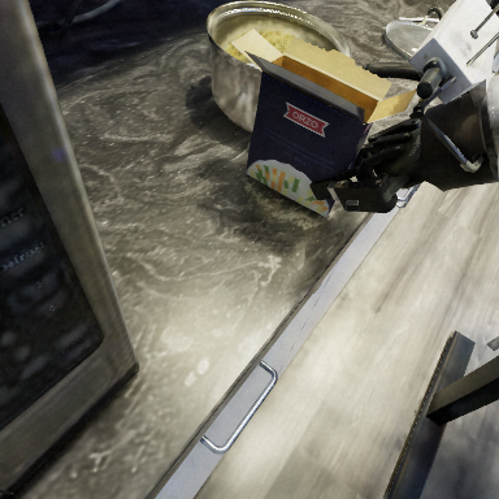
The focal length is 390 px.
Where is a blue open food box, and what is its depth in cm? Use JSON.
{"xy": [316, 109], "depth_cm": 34.3}
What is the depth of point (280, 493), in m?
1.023
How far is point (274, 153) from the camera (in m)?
0.401
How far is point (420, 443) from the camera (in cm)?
110.7
